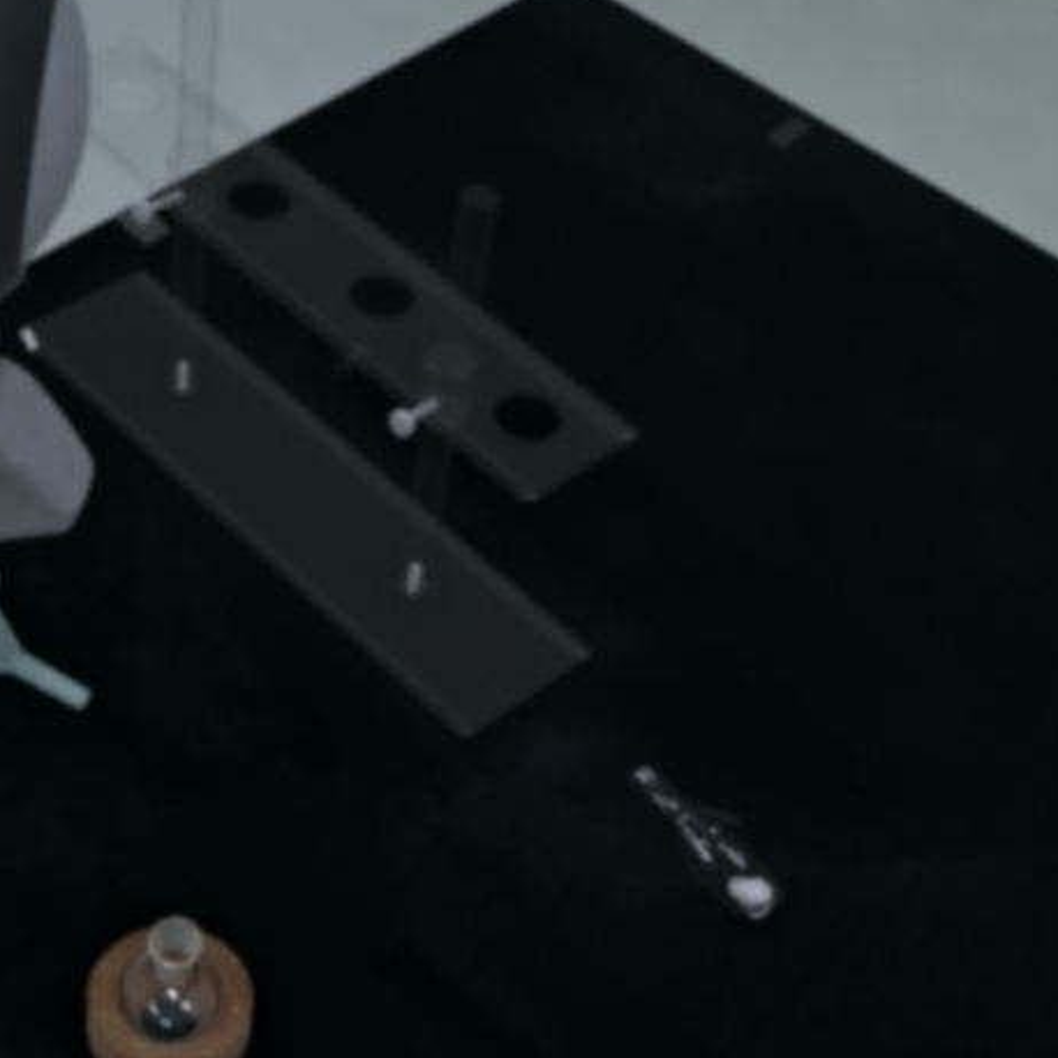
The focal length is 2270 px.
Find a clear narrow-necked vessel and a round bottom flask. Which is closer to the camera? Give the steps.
Clear narrow-necked vessel: at (747, 883), depth ≈ 118.8 cm
Round bottom flask: at (160, 1006), depth ≈ 106.7 cm
Compare the depths: 106.7 < 118.8
Answer: round bottom flask
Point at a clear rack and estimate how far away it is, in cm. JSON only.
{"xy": [435, 622], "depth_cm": 128.5}
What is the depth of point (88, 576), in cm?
129.6
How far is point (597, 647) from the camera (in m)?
1.299
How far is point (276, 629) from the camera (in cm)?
128.5
